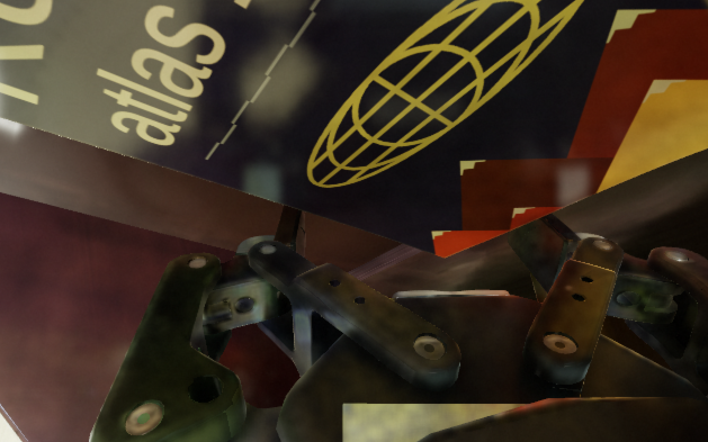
Estimate the distance between the camera and the spot at pixel (656, 229). Round it. Tell me briefly.
Answer: Depth: 21 cm.
How far is the spot at pixel (579, 179) from where the picture was taken? Round it. Tell me briefly.
Answer: I'd estimate 12 cm.
I need to know which of the spot at pixel (59, 358) and the spot at pixel (550, 165) is farther from the camera. Tell me briefly.
Answer: The spot at pixel (59, 358) is more distant.
Can you tell me which is farther away, the spot at pixel (193, 132) or the spot at pixel (32, 228)? Tell me briefly.
Answer: It's the spot at pixel (32, 228).
Please tell me the depth of the spot at pixel (363, 124) as seen from the camera. Round it. Tell me briefly.
Answer: Close to 10 cm.
I want to know how far the spot at pixel (193, 132) is from the spot at pixel (579, 179). Round it. Tell me briefly.
Answer: Roughly 11 cm.
